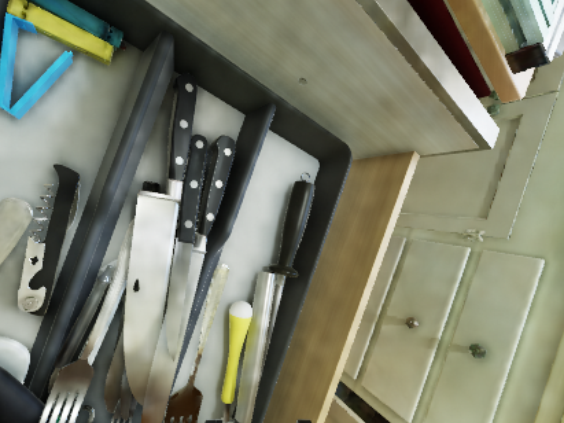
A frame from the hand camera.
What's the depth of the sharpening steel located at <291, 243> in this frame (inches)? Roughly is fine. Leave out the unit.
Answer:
12
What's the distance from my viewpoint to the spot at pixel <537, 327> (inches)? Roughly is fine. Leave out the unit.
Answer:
23
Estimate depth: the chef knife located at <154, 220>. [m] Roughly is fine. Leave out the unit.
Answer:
0.23
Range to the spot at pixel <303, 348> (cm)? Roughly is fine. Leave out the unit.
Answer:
31
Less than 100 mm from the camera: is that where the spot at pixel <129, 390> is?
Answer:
nope
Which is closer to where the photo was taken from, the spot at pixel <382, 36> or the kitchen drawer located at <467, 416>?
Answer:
spot at pixel <382, 36>
